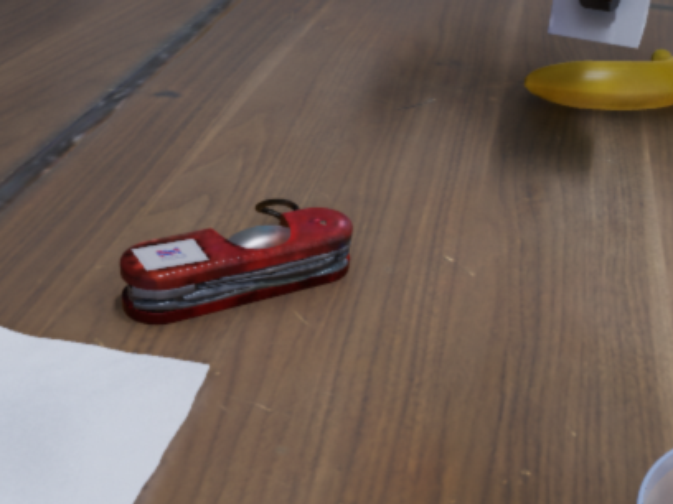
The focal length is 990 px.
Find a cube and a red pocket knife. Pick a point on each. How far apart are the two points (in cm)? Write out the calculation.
Cube: at (588, 27), depth ≈ 54.9 cm
Red pocket knife: at (269, 254), depth ≈ 45.5 cm
Difference in the image plane ≈ 20.7 cm
Depth difference = 54.9 − 45.5 = 9.4 cm
Distance = √(difference in the image plane² + depth difference²) = √(20.7² + 9.4²) = 22.7 cm
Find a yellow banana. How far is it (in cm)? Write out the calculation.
Position in the image: (667, 84)
Edge pixels: (612, 61), (619, 110)
Span in pixels = √((619 − 612)² + (110 − 61)²) = 49 px
Actual span ≈ 3.6 cm
Distance = focal length × actual span ÷ span in pixels = 990 × 3.6 ÷ 49 = 72.7 cm
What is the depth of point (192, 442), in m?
0.38
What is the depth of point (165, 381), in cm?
40.3
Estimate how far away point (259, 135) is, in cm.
63.5
